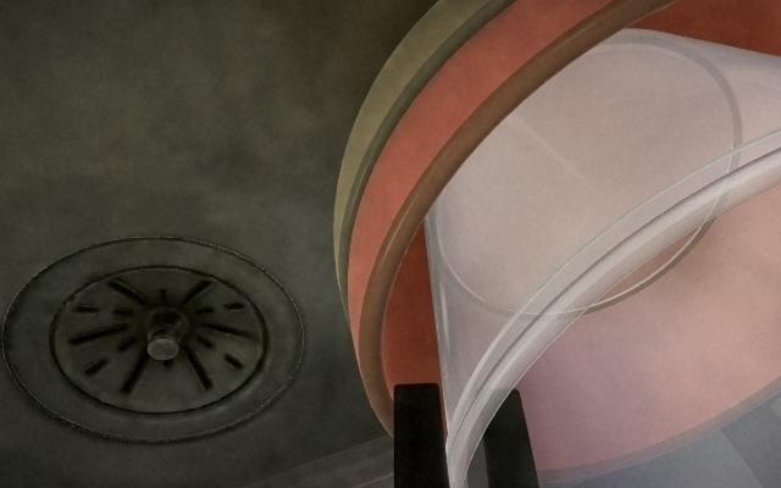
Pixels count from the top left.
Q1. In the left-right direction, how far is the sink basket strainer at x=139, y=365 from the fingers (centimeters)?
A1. left by 12 cm

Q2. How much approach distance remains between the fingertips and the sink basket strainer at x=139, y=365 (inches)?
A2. 5 in

